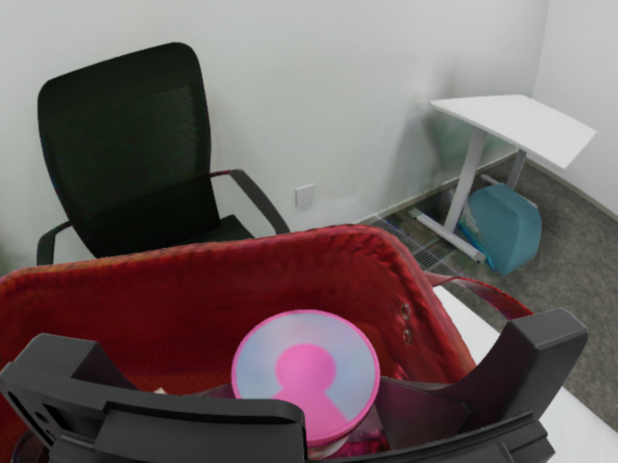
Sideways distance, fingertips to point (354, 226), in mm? Approximately 43 millimeters right.
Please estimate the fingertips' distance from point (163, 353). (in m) Close to 0.156 meters.
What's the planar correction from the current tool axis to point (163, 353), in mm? It's 121 millimeters left and 56 millimeters down.
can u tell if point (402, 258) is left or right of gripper I'm going with right.
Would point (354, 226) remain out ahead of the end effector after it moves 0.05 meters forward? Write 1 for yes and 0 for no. 1
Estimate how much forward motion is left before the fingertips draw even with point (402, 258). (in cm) Point (402, 258): 7.3 centimeters.
